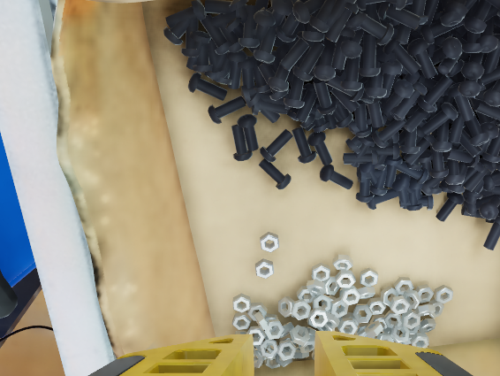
the spot at column 213, row 102 distance (gripper tips):
83 mm
end effector centering move for the spot at column 420, row 157:
right by 46 mm / up by 48 mm
hand-frame displacement to the spot at column 172, row 157:
left by 40 mm / up by 48 mm / forward by 43 mm
fingertip advance needed to reach the spot at column 420, row 157:
44 mm
